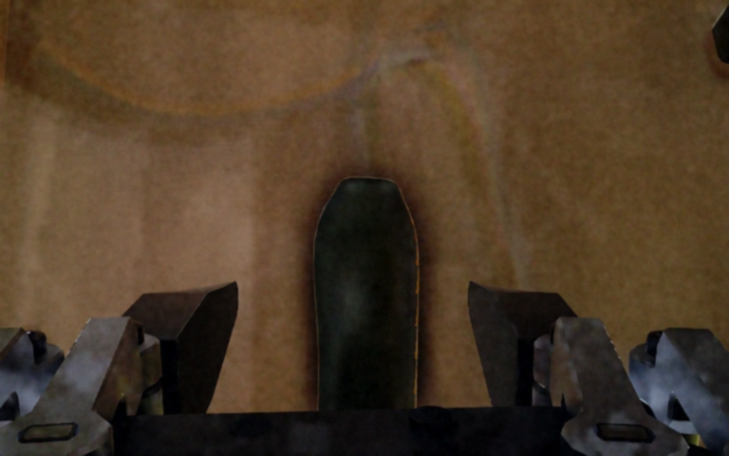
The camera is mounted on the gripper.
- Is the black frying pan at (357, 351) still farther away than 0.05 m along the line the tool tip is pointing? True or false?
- false
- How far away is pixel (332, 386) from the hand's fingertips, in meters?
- 0.046 m away.
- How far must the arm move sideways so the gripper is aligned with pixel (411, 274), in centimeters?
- Probably 1.6 cm to the right.
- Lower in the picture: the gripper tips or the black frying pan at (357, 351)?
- In the picture, the black frying pan at (357, 351) appears lower than the gripper tips.
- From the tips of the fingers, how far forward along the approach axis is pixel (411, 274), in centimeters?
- 4.5 cm ahead.
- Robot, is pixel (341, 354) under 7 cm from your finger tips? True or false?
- true
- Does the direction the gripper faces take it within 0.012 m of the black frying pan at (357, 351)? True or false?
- false
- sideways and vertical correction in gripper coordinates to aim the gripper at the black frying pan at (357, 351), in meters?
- It's 0.001 m to the right and 0.026 m down in the gripper's frame.
